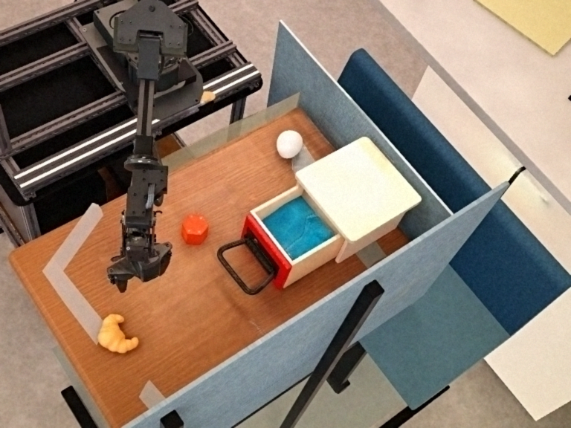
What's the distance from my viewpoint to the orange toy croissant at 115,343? 1.16 m
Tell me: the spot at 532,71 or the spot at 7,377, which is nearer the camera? The spot at 532,71
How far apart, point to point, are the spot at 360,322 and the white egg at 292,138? 0.42 m
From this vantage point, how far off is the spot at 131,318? 1.21 m
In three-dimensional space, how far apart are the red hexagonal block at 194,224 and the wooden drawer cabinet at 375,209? 0.30 m
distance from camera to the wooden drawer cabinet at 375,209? 1.25 m
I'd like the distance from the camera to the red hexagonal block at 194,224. 1.26 m
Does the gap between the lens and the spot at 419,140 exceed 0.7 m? Yes
